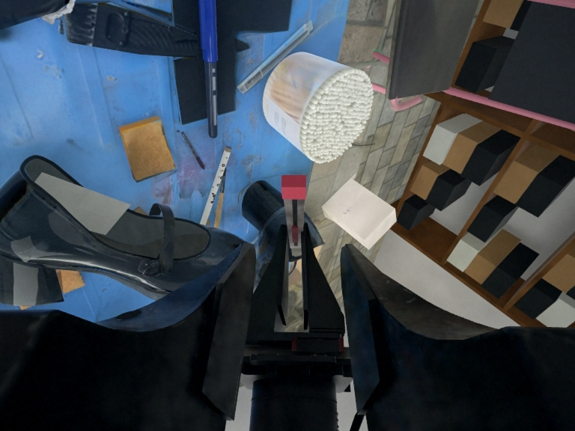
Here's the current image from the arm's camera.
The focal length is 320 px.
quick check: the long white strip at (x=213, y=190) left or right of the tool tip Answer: Left
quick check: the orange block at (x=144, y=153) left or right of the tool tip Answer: Left
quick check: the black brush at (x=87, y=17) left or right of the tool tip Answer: Left
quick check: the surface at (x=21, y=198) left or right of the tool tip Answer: Left
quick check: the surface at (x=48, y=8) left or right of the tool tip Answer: Left
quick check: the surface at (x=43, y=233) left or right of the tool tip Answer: Left
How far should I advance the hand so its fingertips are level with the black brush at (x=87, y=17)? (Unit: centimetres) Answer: 15.2 cm
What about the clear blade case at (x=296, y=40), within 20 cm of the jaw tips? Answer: No
